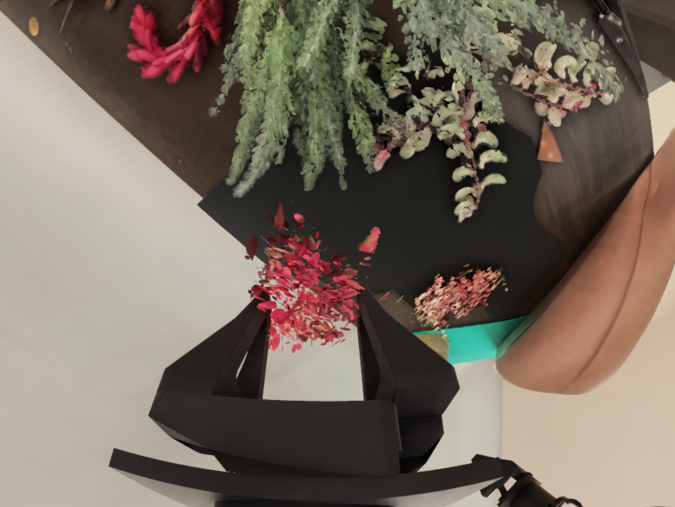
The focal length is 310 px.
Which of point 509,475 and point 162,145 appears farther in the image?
point 509,475

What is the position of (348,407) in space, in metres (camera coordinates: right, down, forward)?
(0.003, 0.040, 0.076)

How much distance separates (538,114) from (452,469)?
25.2 centimetres

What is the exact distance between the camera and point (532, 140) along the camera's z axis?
0.221 metres

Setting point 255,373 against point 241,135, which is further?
point 241,135

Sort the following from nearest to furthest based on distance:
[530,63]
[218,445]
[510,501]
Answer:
1. [218,445]
2. [530,63]
3. [510,501]

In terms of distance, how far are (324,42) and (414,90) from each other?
0.135 metres

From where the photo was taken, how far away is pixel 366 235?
348 millimetres

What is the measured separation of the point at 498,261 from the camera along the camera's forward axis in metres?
0.334

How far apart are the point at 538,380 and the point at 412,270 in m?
0.239

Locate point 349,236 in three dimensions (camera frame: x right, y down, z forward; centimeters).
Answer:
(1.4, -2.0, 35.4)

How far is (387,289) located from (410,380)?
34.0cm

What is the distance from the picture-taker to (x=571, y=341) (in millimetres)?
282

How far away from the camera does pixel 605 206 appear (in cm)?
24.2

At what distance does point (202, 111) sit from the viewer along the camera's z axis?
265mm

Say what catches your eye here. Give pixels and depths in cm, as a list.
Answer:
- orange brown triangle (551, 145): 21.8 cm
- curved red flower (203, 20): 18.0 cm
- large pink flower (443, 294): 36.3 cm
- pinkish brown folded sheet (573, 342): 28.0 cm

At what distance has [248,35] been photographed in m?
0.117

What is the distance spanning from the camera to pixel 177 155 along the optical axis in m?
0.310
